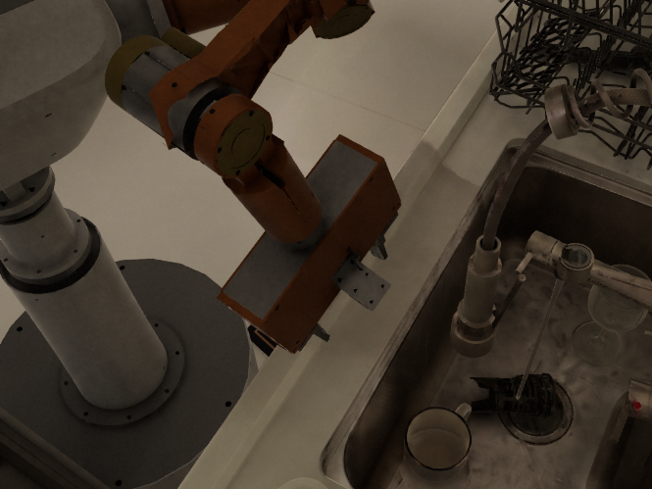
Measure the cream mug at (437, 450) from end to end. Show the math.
True size ≈ 10.4 cm
Edge pixels: (437, 406), (437, 482)
Apparent size = 482 − 406 = 76 px
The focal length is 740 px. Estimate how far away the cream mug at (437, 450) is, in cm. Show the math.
Distance from the camera = focal length × true size ÷ apparent size = 740 × 10.4 ÷ 76 = 101.3 cm
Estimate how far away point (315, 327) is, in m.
0.612
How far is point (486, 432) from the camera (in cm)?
112.1
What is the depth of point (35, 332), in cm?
158.5
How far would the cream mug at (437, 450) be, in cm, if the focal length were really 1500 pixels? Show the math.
Distance from the camera = focal length × true size ÷ apparent size = 1500 × 10.4 ÷ 76 = 205.3 cm
